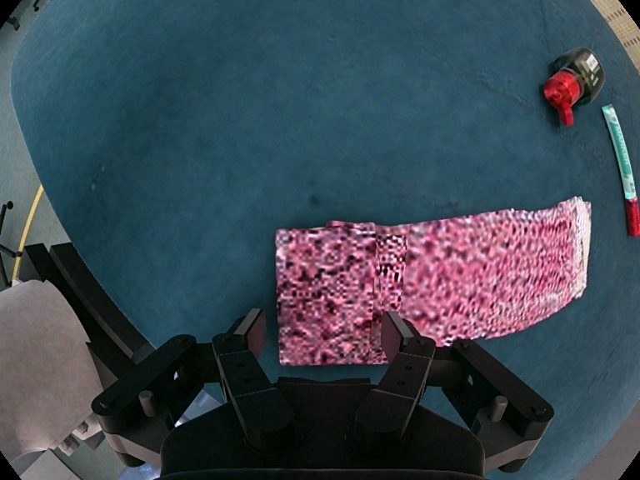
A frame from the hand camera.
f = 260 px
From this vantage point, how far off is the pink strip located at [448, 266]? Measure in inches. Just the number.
6.1

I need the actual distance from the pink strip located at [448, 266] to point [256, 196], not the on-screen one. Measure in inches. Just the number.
5.1

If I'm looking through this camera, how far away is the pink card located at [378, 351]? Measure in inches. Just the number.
6.2

